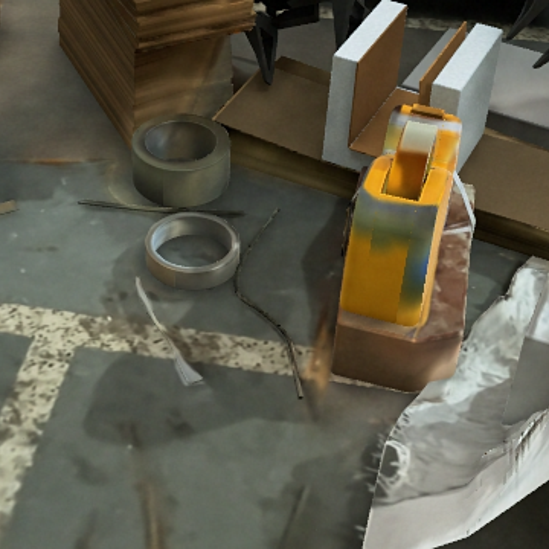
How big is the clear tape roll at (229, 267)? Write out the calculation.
Real span ~ 8.9 cm
Opposite edges: (145, 250), (239, 250)
Apparent span = 239 - 145 = 94 px
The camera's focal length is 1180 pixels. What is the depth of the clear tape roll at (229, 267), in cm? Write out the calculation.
Depth = focal length * real span / apparent span = 1180 * 8.9 / 94 = 111.7 cm
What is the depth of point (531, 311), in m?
1.06
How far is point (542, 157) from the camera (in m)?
1.21
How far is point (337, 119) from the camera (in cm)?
116.6
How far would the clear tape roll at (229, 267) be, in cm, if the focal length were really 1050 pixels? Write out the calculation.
Depth = focal length * real span / apparent span = 1050 * 8.9 / 94 = 99.4 cm
